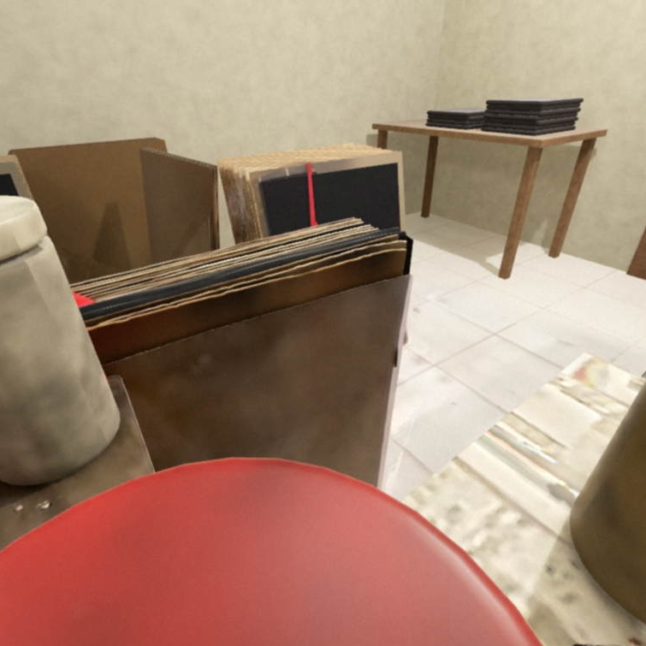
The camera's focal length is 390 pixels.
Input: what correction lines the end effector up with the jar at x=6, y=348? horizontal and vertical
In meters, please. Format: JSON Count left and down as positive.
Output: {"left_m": 0.191, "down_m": -0.036}
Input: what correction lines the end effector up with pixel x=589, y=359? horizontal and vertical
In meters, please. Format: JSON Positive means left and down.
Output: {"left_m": -0.267, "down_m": -0.020}
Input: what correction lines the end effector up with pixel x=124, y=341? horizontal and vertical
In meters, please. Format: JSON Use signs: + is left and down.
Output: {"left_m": 0.209, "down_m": -0.035}
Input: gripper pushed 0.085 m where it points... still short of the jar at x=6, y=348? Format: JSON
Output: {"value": true}
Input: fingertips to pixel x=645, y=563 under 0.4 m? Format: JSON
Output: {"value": true}
